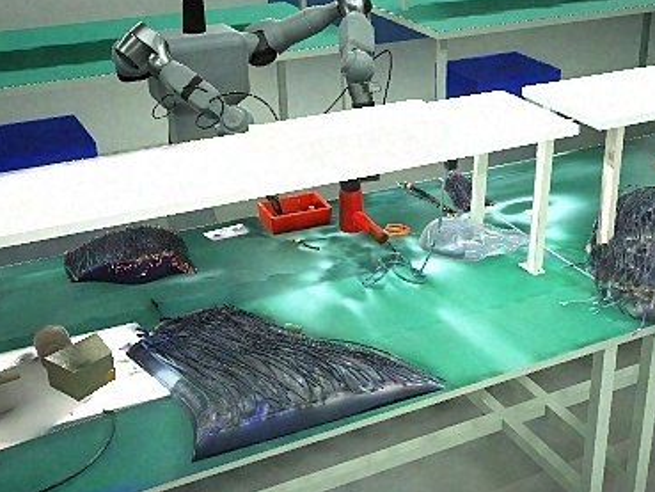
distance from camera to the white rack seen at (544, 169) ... 2.39 m
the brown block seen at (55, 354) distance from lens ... 2.11 m
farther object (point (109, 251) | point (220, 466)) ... point (109, 251)
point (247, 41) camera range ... 3.19 m
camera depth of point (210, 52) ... 3.10 m
